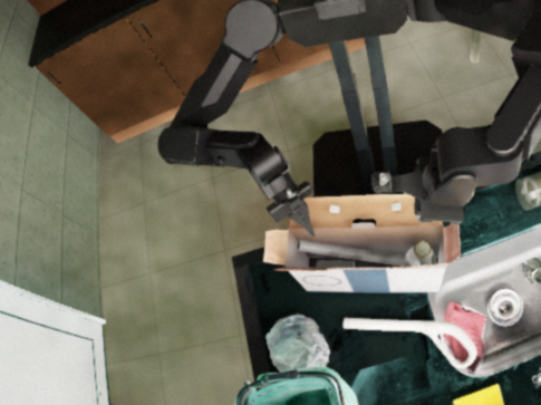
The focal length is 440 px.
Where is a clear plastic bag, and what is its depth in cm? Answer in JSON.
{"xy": [286, 349], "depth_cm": 91.3}
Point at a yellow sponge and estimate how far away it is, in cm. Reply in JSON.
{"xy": [479, 402], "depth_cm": 79.3}
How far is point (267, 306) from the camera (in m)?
1.097
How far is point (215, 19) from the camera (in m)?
2.138
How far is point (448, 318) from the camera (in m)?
1.029
